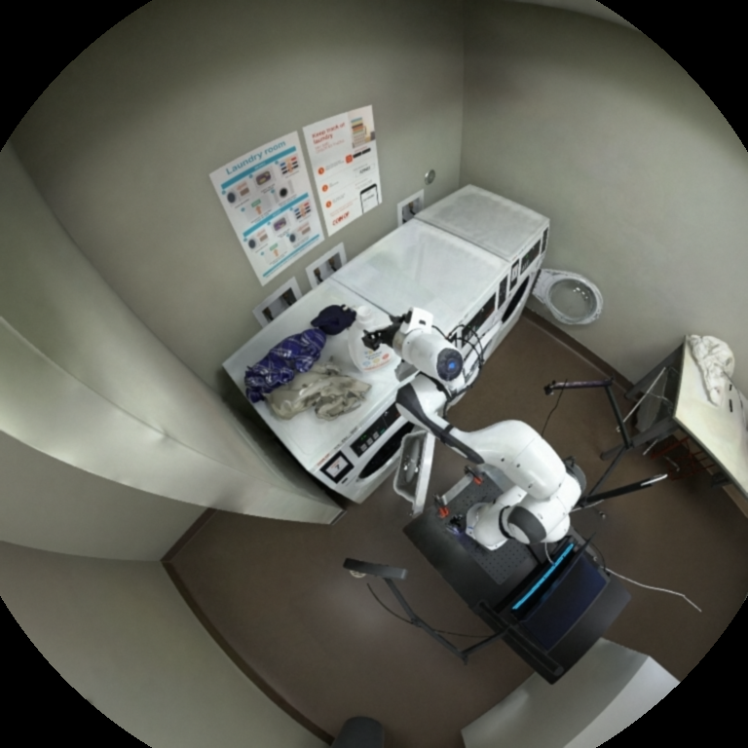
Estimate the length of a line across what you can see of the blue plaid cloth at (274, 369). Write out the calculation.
Actual size ~ 37.7 cm
Opposite edges: (246, 388), (326, 335)
Size in the image = sqrt((326 - 246)**2 + (388 - 335)**2) = 96 px
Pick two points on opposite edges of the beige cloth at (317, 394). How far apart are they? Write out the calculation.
Actual size ~ 30.9 cm
Opposite edges: (277, 415), (352, 377)
Size in the image = sqrt((352 - 277)**2 + (415 - 377)**2) = 84 px
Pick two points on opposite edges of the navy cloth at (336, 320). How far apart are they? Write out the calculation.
Actual size ~ 11.9 cm
Opposite edges: (329, 305), (342, 330)
Size in the image = sqrt((342 - 329)**2 + (330 - 305)**2) = 28 px
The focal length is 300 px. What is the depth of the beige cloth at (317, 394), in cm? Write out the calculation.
Depth = focal length * actual size / size in the image = 300 * 30.9 / 84 = 110.4 cm
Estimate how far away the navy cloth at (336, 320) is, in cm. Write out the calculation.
Depth = focal length * actual size / size in the image = 300 * 11.9 / 28 = 127.5 cm
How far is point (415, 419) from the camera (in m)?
0.660
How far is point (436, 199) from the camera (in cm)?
195.7
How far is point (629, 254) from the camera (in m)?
1.381
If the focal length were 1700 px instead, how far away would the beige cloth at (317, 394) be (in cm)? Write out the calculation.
Depth = focal length * actual size / size in the image = 1700 * 30.9 / 84 = 625.4 cm
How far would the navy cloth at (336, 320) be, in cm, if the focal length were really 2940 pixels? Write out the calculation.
Depth = focal length * actual size / size in the image = 2940 * 11.9 / 28 = 1249.5 cm
